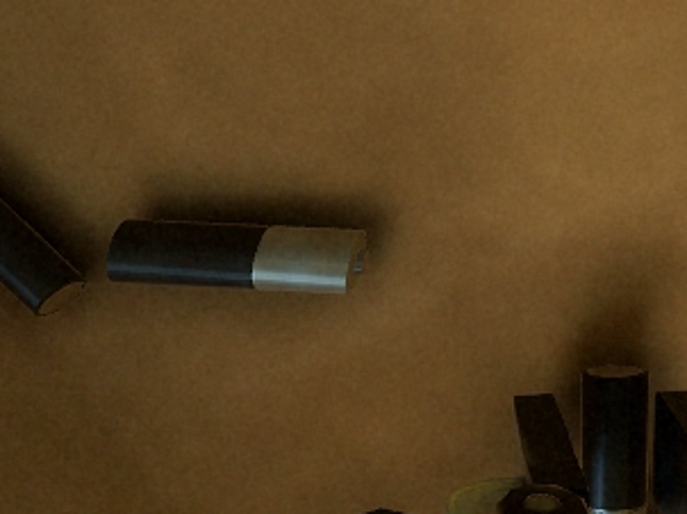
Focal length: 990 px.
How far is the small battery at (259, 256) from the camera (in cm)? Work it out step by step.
Real span ≈ 4.3 cm
Endpoints: (109, 250), (368, 262)
Apparent span = √((368 - 109)² + (262 - 250)²) = 259 px
Depth = focal length × real span / apparent span = 990 × 4.3 / 259 = 16.4 cm
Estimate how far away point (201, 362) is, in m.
0.18
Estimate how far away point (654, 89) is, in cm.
16.5
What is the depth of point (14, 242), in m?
0.16
